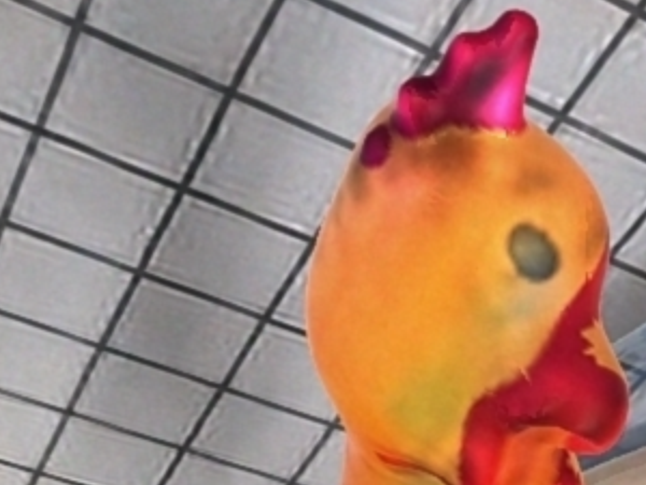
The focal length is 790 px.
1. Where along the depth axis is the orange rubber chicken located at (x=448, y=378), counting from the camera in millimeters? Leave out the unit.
104
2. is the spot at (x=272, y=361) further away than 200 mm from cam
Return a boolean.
true
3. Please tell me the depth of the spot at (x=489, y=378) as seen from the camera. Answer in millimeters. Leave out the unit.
99
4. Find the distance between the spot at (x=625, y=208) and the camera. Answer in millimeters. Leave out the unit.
261
